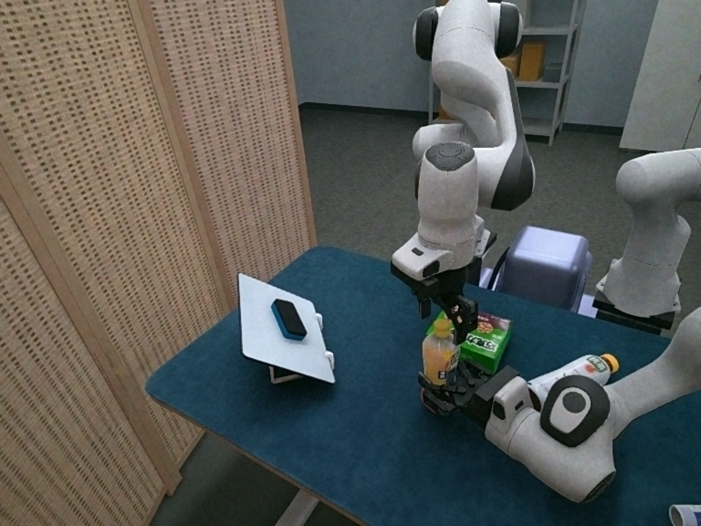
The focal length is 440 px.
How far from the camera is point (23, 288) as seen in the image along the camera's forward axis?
95.9 cm

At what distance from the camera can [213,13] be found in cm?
132.5

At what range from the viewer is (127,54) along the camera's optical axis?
1.16 m

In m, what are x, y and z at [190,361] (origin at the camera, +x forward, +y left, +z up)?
(1.077, 0.395, -0.242)

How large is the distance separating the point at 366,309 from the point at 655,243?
69.4cm

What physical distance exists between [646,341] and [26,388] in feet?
4.65

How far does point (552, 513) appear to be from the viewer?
720mm

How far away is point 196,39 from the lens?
51.79 inches

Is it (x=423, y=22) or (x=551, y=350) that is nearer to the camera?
(x=423, y=22)

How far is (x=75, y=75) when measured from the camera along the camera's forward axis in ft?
3.38

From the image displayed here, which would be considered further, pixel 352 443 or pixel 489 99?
pixel 352 443

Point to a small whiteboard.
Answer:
[308,353]

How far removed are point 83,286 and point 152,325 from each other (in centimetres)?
29.2

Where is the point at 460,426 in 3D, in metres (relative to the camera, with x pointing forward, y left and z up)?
(0.869, -0.219, -0.324)

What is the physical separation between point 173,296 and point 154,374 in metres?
0.44

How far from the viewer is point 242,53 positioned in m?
1.44

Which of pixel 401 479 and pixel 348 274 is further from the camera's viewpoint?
pixel 348 274

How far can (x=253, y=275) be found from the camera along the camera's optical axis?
179.4cm
